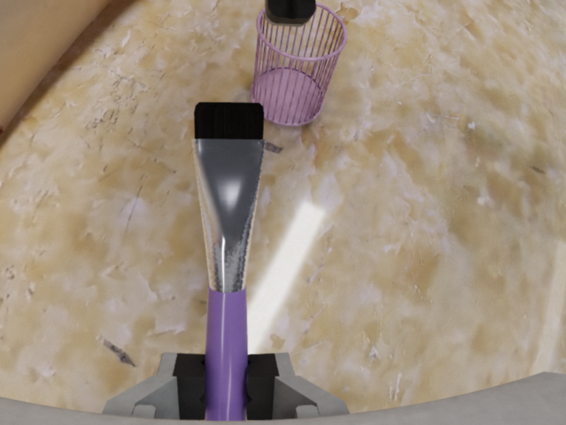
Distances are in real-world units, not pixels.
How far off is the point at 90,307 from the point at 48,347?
0.053 m

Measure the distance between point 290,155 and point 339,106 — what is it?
83 millimetres

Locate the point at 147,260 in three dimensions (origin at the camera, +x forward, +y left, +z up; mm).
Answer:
(329, 114, -42)

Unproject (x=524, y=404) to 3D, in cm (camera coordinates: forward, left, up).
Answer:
(8.2, -6.1, -4.8)

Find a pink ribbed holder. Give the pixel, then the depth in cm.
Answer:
(274, 88), 40.8 cm

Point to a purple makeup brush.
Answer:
(220, 137)

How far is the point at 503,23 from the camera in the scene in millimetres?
524

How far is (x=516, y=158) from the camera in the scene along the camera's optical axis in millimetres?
426

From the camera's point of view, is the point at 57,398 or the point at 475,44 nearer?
the point at 57,398

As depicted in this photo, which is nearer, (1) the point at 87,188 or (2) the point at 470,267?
(1) the point at 87,188

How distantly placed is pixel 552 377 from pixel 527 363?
321mm

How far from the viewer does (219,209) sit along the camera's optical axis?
0.373 feet

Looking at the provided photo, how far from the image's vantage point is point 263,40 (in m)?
0.306

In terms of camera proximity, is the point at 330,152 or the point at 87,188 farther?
the point at 330,152

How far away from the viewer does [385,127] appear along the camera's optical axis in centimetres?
41.2

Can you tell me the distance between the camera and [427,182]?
39.5 cm

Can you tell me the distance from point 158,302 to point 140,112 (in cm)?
19.0

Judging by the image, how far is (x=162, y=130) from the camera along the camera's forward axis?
14.79 inches

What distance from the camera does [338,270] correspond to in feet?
1.149
